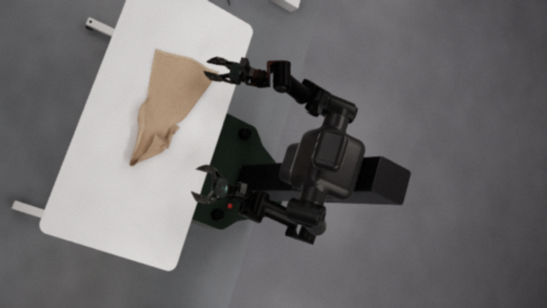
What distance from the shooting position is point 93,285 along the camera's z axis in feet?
10.48

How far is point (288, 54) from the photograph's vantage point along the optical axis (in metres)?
3.91

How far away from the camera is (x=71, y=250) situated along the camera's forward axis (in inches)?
123.71

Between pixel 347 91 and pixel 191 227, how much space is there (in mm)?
1451

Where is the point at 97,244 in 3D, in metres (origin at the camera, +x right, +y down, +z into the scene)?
(-0.706, 0.363, 2.430)

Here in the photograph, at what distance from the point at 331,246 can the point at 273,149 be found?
0.78 m

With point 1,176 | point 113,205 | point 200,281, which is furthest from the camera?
point 200,281

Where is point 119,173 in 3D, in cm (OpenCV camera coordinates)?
(-63.6, 7.9, 249.1)

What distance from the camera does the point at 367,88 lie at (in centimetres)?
424.6

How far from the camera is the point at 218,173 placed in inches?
99.34

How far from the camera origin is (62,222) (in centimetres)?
236.2

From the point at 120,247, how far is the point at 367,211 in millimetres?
2139

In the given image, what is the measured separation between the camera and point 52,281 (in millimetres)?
3086

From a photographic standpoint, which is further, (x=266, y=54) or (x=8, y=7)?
(x=266, y=54)

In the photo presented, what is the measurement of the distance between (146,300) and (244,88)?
4.513 feet

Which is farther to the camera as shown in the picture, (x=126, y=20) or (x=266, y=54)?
(x=266, y=54)

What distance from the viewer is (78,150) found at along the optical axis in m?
2.41

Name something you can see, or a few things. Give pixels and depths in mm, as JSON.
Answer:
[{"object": "crumpled tan cloth", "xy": [183, 79], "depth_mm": 2658}]
